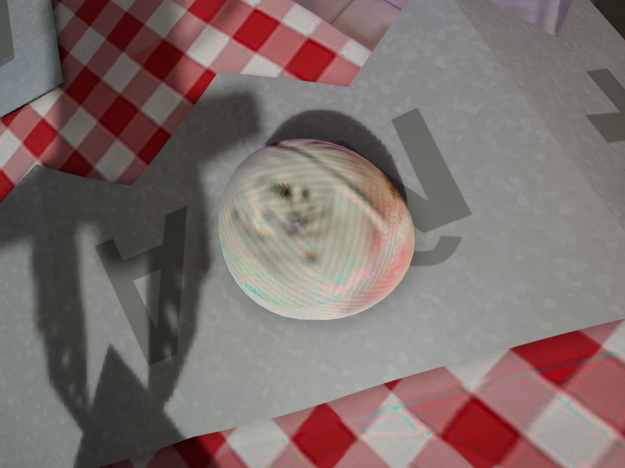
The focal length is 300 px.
Operator: Guess how far the point at (386, 179) is from the lens. Reply in plain English.
Robot: The estimated depth of the point at (386, 179) from the camera is 9.0 cm.
Operator: Guess how far the point at (592, 63) is from the lens. Reply in plain English.
Robot: The estimated depth of the point at (592, 63) from the camera is 13.8 cm.
Operator: Guess how far the point at (555, 94) is from the lens. Reply in plain English.
Robot: The estimated depth of the point at (555, 94) from the camera is 12.1 cm.
Operator: Guess how far the point at (312, 375) is from the lens. Reply in plain English.
Robot: The estimated depth of the point at (312, 375) from the camera is 11.5 cm.
Operator: Guess how far the point at (207, 367) is from the lens. Reply in plain English.
Robot: The estimated depth of the point at (207, 367) from the camera is 12.5 cm.
